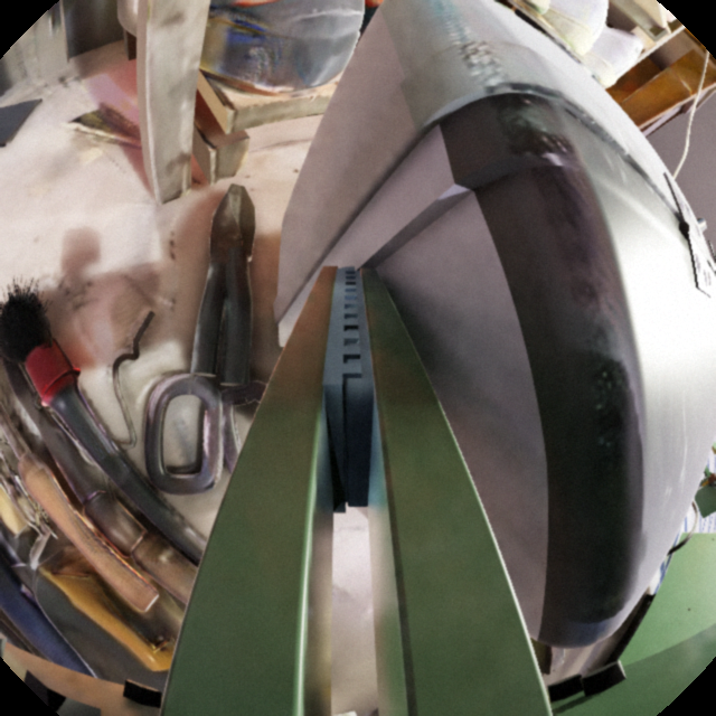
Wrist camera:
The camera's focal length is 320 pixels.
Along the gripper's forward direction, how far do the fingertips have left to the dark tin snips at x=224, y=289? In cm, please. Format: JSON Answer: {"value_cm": 11.2}
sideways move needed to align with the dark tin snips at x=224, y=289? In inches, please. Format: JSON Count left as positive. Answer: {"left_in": 3.1}
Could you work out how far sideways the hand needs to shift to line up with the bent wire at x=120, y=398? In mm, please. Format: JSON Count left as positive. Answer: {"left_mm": 137}
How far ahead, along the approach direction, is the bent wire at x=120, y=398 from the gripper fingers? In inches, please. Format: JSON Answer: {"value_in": 2.0}
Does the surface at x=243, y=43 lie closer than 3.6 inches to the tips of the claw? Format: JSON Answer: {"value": false}
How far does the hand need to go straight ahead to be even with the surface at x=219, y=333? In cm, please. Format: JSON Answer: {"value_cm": 9.4}
